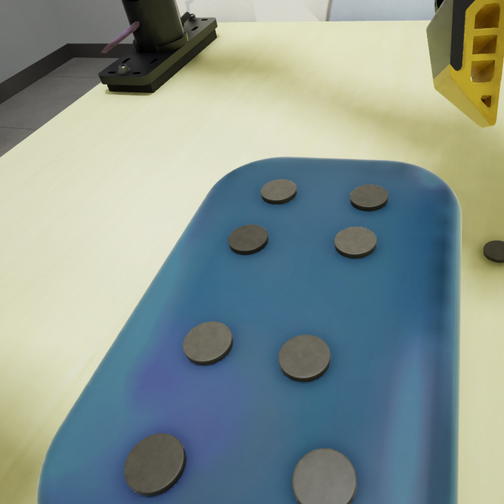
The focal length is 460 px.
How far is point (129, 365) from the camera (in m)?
0.177
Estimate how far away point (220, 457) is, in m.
0.147
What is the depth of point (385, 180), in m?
0.244
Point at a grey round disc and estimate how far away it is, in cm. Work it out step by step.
Location: (335, 480)
Endpoints: (292, 482), (356, 482)
Apparent size = 356 - 292 = 64 px
Real size ≈ 1.9 cm
Depth = focal length × real size / apparent size = 460 × 1.9 / 64 = 13.7 cm
